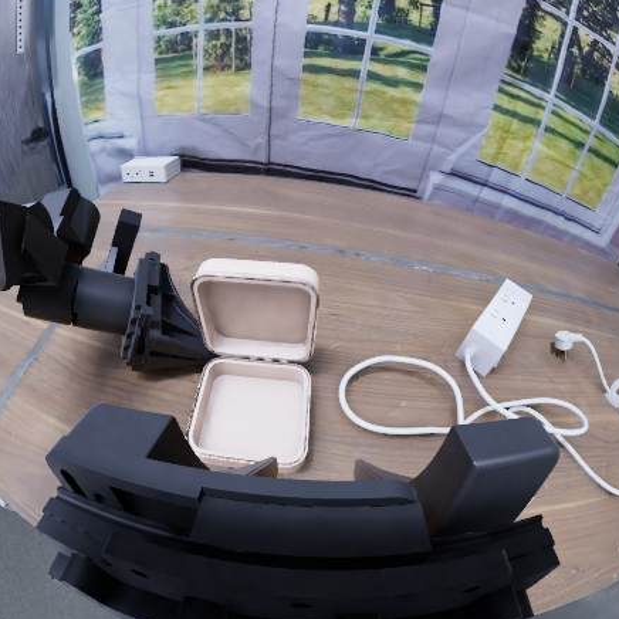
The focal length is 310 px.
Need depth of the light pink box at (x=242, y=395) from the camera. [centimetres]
28.1 centimetres.
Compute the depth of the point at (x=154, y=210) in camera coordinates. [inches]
21.0 inches.
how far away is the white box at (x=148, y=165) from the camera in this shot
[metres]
0.601 metres.
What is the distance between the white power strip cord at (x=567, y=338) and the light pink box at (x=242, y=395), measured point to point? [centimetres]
40.7 centimetres.
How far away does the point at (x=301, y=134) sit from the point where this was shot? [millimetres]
581 millimetres.
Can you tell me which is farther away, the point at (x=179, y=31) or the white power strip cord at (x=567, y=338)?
The point at (x=179, y=31).
